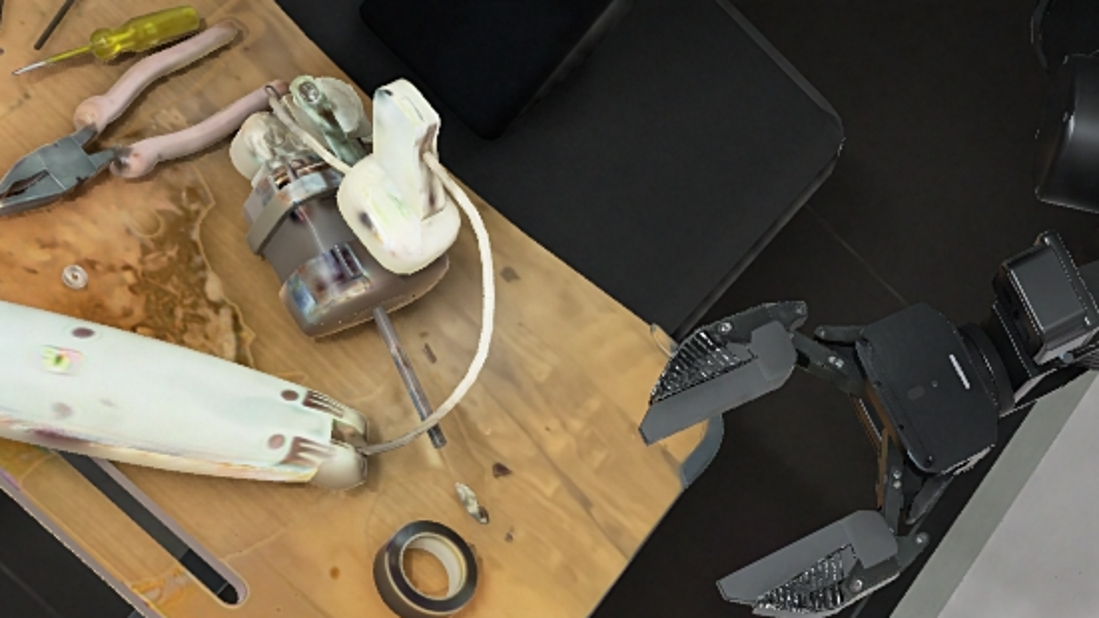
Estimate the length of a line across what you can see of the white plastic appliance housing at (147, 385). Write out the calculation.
Real size ≈ 6.9 cm
Opposite edges: (130, 464), (158, 339)
Size in pixels = √((158 - 130)² + (464 - 339)²) = 128 px
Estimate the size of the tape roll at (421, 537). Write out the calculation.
Real size ≈ 5.8 cm
Opposite edges: (389, 608), (460, 537)
Size in pixels = √((460 - 389)² + (608 - 537)²) = 100 px
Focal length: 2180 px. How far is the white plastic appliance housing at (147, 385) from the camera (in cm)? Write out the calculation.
Depth = focal length · real size / size in pixels = 2180 · 6.9 / 128 = 117.5 cm
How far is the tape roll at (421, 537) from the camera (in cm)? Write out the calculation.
Depth = focal length · real size / size in pixels = 2180 · 5.8 / 100 = 126.4 cm
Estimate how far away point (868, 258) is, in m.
2.240
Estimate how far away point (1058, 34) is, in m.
1.211
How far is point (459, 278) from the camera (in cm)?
132.5
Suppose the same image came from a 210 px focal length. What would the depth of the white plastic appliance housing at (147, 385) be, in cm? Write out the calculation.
Depth = focal length · real size / size in pixels = 210 · 6.9 / 128 = 11.3 cm
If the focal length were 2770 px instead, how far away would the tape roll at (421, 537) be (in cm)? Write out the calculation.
Depth = focal length · real size / size in pixels = 2770 · 5.8 / 100 = 160.7 cm
